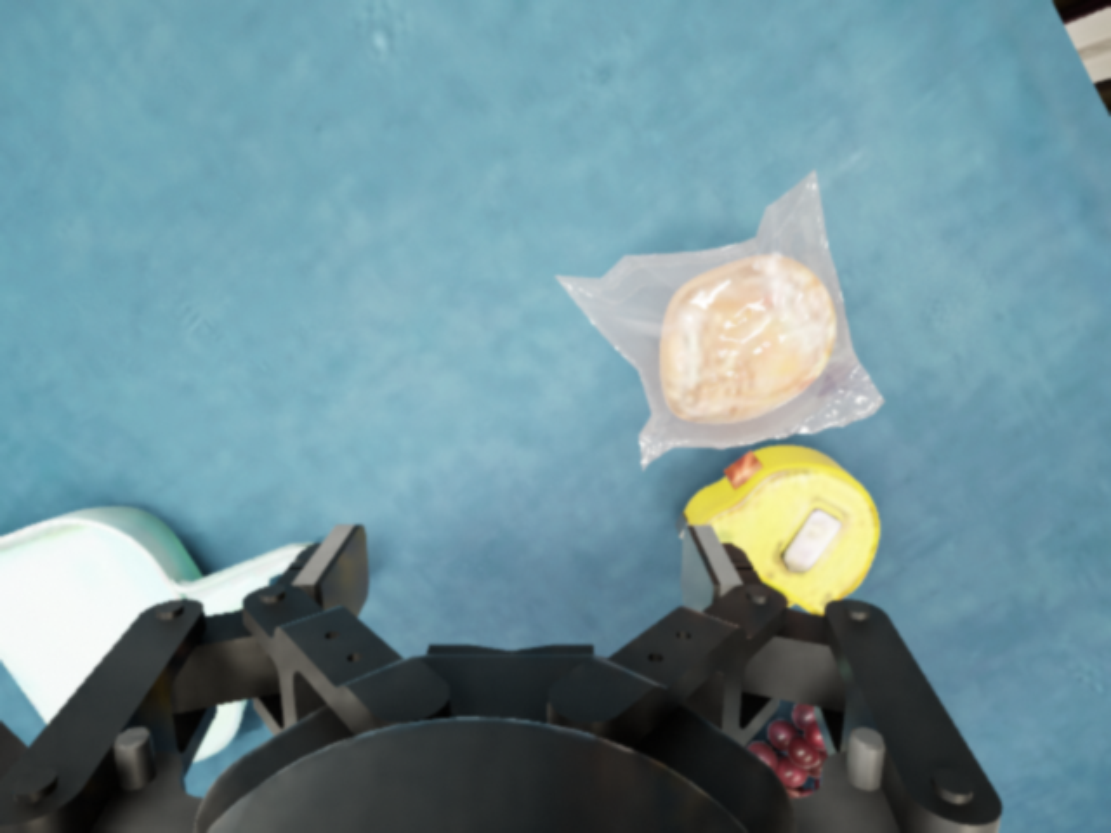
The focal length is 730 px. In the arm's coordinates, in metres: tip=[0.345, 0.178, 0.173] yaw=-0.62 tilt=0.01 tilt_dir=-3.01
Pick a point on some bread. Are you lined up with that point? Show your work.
Bread: pixel (775, 332)
Spot straight below the gripper: (541, 414)
Offset right in the image ≈ 0.096 m
Offset up in the image ≈ 0.045 m
Image right, in the arm's axes = (cos(yaw), sin(yaw)) = (cos(-0.62), sin(-0.62)) = (0.814, -0.581)
Image up, in the arm's axes = (-sin(yaw), cos(yaw)) = (0.581, 0.814)
Move = offset right · image right + offset up · image up = 0.096 · (0.814, -0.581) + 0.045 · (0.581, 0.814) = (0.104, -0.019) m
New position = tip + move = (0.345, 0.178) + (0.104, -0.019) = (0.449, 0.159) m
Length of the move = √(0.104² + (-0.019)²) = 0.106 m
Lined up (within 0.02 m)? 0.106 ≥ 0.02, so no
